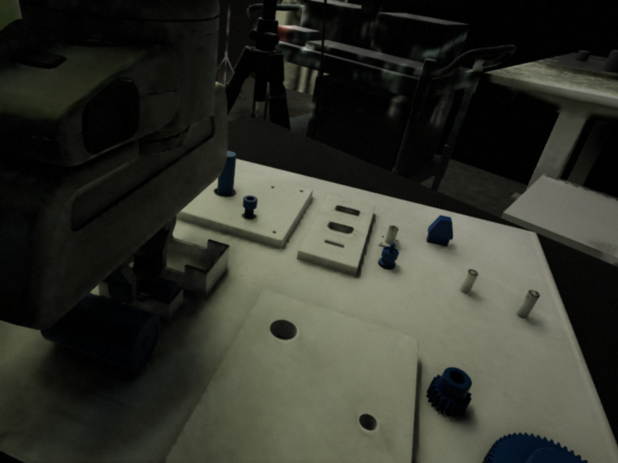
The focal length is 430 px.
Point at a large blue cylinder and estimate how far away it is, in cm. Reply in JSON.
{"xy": [95, 320], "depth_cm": 23.6}
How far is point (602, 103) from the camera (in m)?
1.162
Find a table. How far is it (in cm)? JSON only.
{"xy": [595, 77], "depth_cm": 142.7}
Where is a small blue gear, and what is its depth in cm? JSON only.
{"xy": [456, 382], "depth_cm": 24.9}
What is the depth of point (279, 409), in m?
0.221
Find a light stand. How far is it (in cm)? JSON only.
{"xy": [263, 66], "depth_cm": 68.3}
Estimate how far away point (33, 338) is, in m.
0.260
